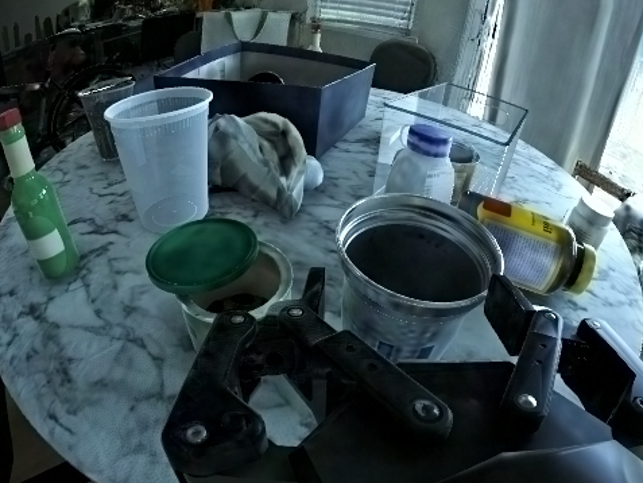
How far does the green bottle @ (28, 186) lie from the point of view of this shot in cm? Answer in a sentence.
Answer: The camera sees the green bottle @ (28, 186) at a depth of 25.9 cm.
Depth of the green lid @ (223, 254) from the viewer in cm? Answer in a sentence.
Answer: The camera depth at the green lid @ (223, 254) is 25.3 cm.
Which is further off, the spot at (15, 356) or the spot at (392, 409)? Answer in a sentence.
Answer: In terms of distance to the camera, between the spot at (15, 356) and the spot at (392, 409) the larger belongs to the spot at (15, 356).
